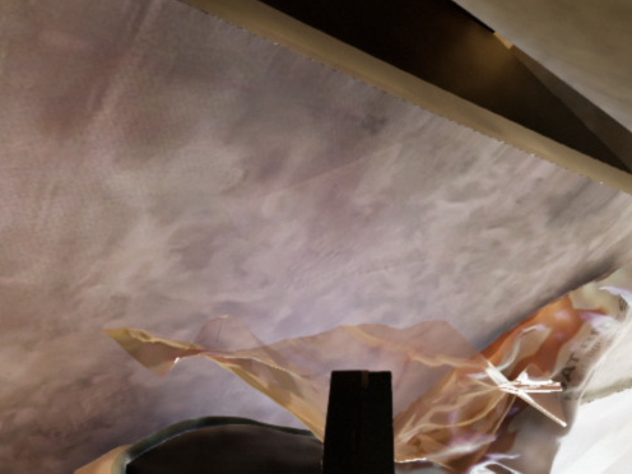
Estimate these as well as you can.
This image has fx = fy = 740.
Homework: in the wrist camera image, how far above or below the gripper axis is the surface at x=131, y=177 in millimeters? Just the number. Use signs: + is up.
17
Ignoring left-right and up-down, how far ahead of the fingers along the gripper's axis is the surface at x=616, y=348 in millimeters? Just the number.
242
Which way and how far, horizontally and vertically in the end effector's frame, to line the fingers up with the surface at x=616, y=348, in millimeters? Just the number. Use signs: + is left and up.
(-147, -192)
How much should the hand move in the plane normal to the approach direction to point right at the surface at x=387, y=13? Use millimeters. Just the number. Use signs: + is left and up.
(-13, -43)
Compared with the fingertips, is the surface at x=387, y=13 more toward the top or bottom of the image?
top
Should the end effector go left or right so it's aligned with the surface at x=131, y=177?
left
